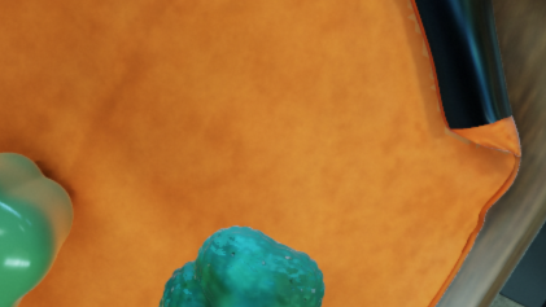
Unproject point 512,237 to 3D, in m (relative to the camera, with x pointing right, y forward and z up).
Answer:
(0.083, 0.222, -0.029)

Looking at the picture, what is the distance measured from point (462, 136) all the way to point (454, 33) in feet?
0.111

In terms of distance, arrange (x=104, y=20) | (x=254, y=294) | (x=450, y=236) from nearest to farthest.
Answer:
(x=254, y=294) → (x=104, y=20) → (x=450, y=236)

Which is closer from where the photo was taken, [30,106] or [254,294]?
[254,294]

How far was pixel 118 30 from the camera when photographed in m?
0.198

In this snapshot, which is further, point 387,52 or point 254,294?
point 387,52

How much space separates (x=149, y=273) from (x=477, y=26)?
0.133m

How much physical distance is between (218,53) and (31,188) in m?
0.072

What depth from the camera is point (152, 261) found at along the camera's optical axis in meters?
0.212

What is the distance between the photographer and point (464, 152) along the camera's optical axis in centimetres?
21.2

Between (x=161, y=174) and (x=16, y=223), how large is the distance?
0.061m

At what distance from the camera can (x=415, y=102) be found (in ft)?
0.685

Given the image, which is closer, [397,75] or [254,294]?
[254,294]

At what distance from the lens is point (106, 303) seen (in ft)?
0.703

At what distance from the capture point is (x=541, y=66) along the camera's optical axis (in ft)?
0.695

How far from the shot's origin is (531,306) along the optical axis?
2.942 feet

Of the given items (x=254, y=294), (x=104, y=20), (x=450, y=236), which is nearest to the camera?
(x=254, y=294)

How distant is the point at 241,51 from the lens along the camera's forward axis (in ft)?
0.663

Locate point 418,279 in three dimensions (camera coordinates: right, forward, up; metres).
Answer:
(0.050, 0.219, -0.044)

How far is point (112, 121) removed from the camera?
203 millimetres

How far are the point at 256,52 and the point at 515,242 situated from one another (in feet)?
0.367

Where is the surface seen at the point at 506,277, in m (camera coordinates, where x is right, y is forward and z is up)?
(0.083, 0.227, -0.045)

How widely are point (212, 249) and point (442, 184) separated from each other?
4.18 inches
